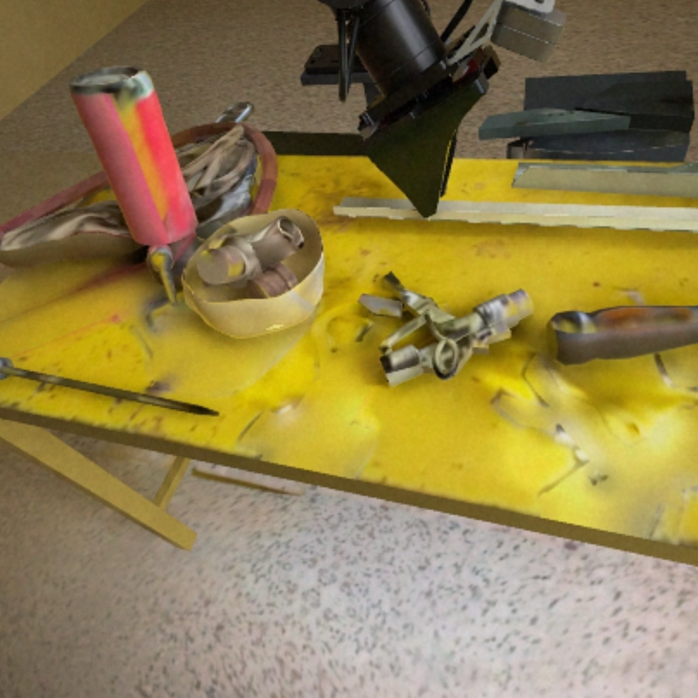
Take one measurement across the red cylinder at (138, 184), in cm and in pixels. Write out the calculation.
Physical size ≈ 5.6 cm
Opposite edges: (116, 195), (179, 167)
Size in the image = √((179 - 116)² + (195 - 167)²) = 69 px
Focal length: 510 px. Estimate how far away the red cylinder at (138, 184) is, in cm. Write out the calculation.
Depth = focal length · physical size / size in the image = 510 · 5.6 / 69 = 41.4 cm
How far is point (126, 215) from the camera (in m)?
0.435
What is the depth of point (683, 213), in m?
0.404
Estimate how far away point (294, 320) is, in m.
0.407
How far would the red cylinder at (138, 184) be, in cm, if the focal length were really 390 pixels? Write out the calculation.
Depth = focal length · physical size / size in the image = 390 · 5.6 / 69 = 31.7 cm
